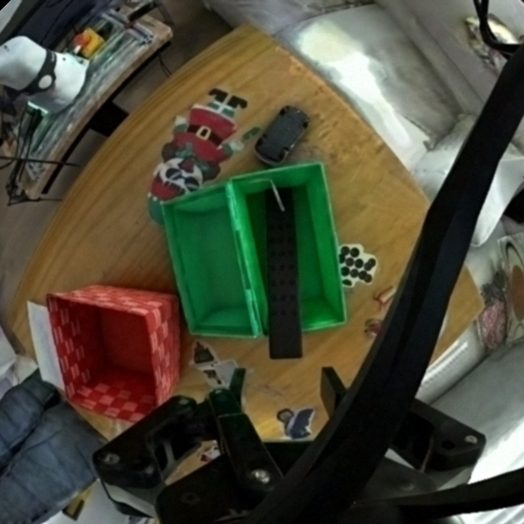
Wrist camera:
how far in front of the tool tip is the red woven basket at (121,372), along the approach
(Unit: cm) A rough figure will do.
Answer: roughly 12 cm
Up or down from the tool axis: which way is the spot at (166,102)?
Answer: up
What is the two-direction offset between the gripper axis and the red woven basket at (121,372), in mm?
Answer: 202 mm left and 64 mm down
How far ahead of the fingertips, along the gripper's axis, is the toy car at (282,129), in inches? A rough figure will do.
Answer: roughly 3 in
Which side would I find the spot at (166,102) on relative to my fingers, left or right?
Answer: left
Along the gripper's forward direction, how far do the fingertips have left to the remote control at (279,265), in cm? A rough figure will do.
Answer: roughly 7 cm
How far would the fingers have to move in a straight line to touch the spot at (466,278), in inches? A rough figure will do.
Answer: roughly 11 in
